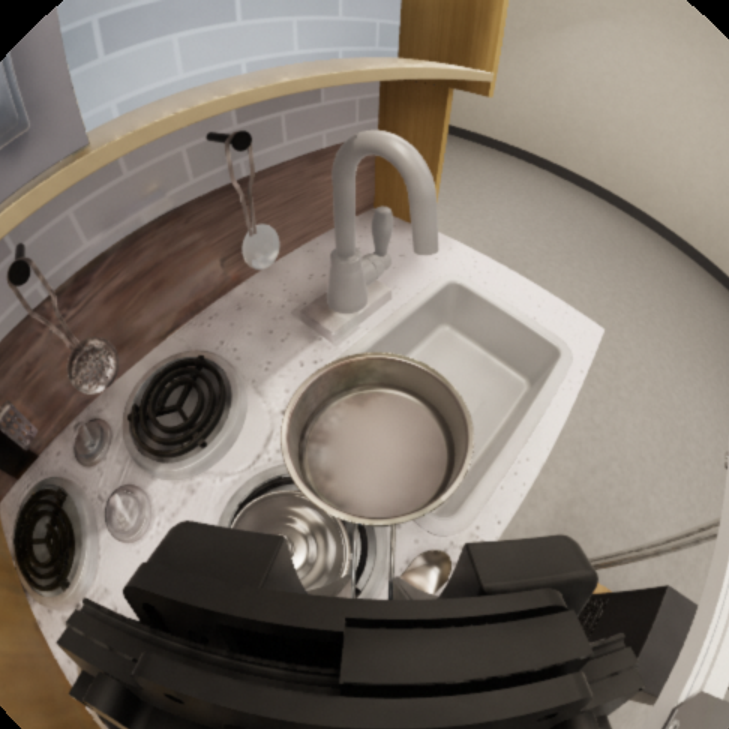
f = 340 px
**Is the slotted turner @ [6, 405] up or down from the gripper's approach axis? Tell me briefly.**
The gripper should go up.

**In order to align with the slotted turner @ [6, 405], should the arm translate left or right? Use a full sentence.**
Compared with the jaws, the slotted turner @ [6, 405] is off to the left.

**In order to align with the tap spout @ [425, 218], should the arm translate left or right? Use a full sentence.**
Compared with the jaws, the tap spout @ [425, 218] is off to the right.

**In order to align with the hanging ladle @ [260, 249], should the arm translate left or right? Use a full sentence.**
Compared with the jaws, the hanging ladle @ [260, 249] is off to the left.

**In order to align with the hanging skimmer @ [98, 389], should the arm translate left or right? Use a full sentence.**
Compared with the jaws, the hanging skimmer @ [98, 389] is off to the left.

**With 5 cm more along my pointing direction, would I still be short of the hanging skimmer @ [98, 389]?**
Yes

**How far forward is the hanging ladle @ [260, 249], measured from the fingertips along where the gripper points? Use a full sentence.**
Ignoring sideways offset, the hanging ladle @ [260, 249] is ahead of the fingertips along the tool axis by 23.7 cm.

